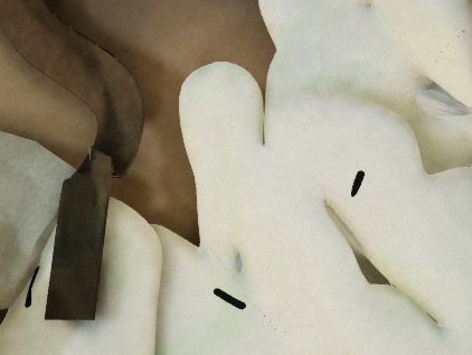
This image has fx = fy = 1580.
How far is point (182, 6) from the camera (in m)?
0.821
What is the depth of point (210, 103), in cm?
74.9
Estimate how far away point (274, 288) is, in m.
0.719
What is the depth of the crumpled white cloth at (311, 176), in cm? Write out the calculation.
True size: about 11.4 cm
Edge pixels: (198, 216), (423, 137)
Size in pixels = sqrt((423 - 198)^2 + (216 - 137)^2) = 238 px
Depth = focal length * true size / size in pixels = 1580 * 11.4 / 238 = 75.7 cm
